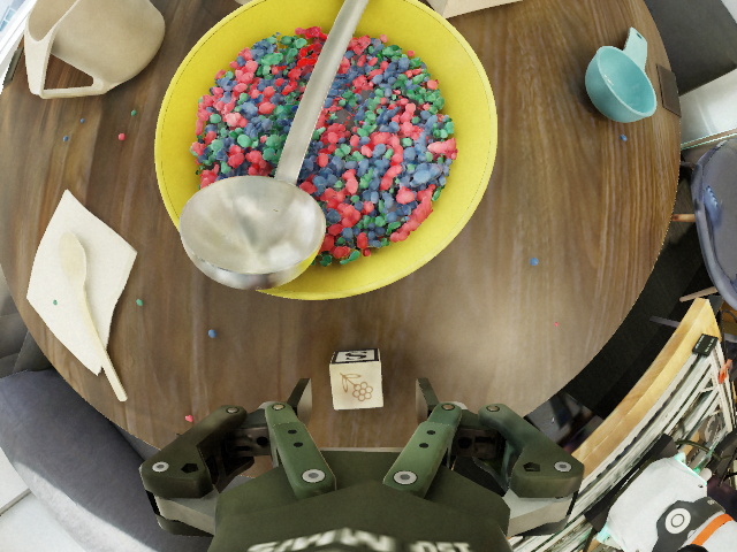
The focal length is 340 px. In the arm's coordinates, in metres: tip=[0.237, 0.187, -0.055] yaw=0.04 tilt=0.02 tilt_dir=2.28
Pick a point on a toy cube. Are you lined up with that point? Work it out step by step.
Toy cube: at (351, 378)
Where the gripper would land: (364, 386)
Gap right in the picture ≈ -0.007 m
Gap up in the picture ≈ 0.005 m
Picture right, in the arm's axes = (cos(yaw), sin(yaw)) = (cos(0.04), sin(0.04)) = (0.999, 0.040)
Picture up, in the arm's axes = (-sin(yaw), cos(yaw)) = (-0.040, 0.999)
Move = gap right × picture right + gap up × picture up = -0.007 × (0.999, 0.040) + 0.005 × (-0.040, 0.999) = (-0.007, 0.005) m
Goal = tip + move = (0.237, 0.187) + (-0.007, 0.005) = (0.230, 0.192) m
Distance to move = √((-0.007)² + 0.005²) = 0.009 m
Lined up (within 0.02 m)? 0.009 < 0.02, so yes
